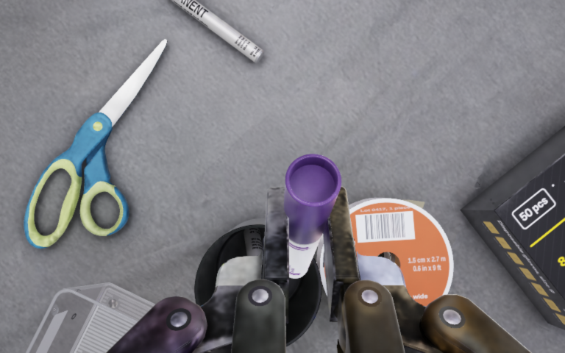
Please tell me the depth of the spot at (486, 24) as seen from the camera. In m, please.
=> ~0.395 m
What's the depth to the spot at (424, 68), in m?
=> ~0.390 m
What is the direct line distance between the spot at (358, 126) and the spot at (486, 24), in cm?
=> ~15.2 cm
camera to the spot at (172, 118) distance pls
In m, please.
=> ~0.385 m
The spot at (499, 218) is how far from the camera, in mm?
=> ~335 mm
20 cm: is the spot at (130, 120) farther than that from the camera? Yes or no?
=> yes
